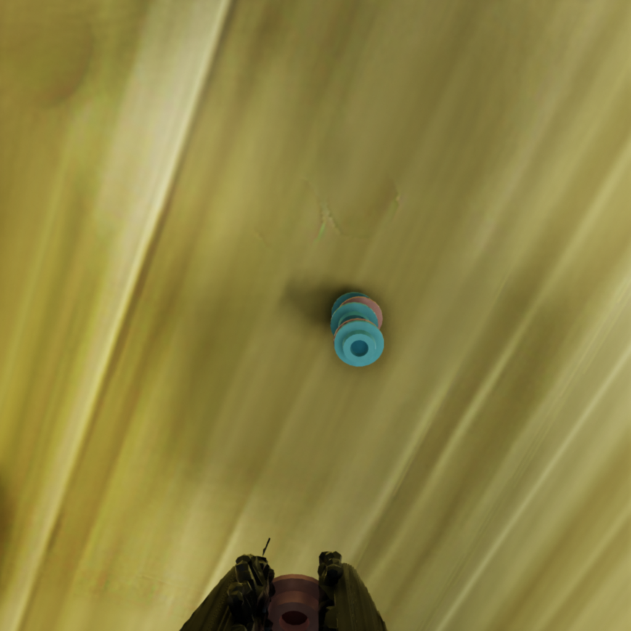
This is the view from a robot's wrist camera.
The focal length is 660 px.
The distance from the camera to pixel [322, 564] comes out to 8.7 cm.
From the lens, pixel [352, 304] is about 15.9 cm away.
The distance from pixel [257, 562] to pixel [352, 304] is 8.3 cm.
